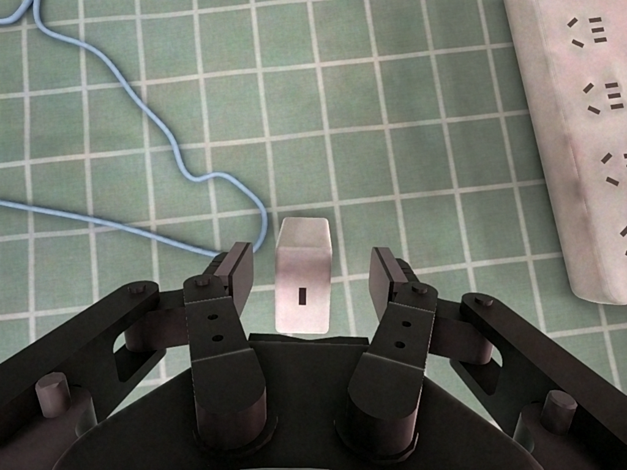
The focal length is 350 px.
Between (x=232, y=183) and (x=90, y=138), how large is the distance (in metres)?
0.096

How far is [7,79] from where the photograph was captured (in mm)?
226

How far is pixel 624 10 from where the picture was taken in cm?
20.4

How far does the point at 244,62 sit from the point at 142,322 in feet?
0.617

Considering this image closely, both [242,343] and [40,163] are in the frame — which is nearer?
[242,343]

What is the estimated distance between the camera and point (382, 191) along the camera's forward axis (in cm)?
22.0

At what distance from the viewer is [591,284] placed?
19.4cm

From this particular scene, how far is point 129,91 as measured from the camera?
0.222m

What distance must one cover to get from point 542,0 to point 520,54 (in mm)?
29

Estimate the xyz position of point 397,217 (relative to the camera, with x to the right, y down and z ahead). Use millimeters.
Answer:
(53, -11, 218)

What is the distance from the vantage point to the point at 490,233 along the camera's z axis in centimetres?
21.8

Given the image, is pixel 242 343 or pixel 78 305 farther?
pixel 78 305

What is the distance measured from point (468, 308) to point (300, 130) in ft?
0.524

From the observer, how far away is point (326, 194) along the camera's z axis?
0.720 feet

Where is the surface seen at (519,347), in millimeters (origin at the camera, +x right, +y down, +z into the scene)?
(51, 28, 86)

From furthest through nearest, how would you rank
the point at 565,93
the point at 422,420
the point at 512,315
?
the point at 565,93 > the point at 512,315 > the point at 422,420

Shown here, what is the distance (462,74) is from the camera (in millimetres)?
230
